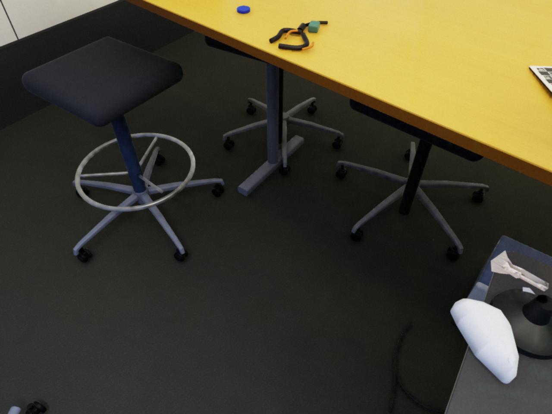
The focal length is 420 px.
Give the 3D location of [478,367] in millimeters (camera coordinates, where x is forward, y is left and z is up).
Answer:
(561, -271, -215)

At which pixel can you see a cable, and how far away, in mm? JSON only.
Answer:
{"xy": [399, 342], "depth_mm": 1606}

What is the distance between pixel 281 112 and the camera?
7.009ft

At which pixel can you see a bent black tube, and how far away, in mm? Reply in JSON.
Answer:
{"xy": [282, 30], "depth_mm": 1078}

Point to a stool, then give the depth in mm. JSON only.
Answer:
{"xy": [77, 85], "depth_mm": 1454}

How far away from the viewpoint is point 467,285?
1796mm

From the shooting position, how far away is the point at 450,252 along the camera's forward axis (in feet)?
6.092

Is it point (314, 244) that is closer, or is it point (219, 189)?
point (314, 244)

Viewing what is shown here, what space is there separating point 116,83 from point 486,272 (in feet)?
4.904

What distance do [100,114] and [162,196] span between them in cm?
84.0

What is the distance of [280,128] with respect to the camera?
7.219 feet

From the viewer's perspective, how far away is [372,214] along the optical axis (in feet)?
6.296

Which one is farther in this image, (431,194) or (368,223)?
(431,194)

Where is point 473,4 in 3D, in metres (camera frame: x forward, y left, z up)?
(1.237, -0.584, 0.598)

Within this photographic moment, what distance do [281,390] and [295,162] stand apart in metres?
1.256

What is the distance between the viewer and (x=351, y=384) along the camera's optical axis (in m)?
1.504

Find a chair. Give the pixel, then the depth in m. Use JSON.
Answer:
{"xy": [421, 155], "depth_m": 1.667}

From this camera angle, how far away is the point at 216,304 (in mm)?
1730

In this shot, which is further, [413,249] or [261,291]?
[413,249]

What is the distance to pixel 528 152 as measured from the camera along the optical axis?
75.6cm

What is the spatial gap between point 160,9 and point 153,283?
3.576 feet
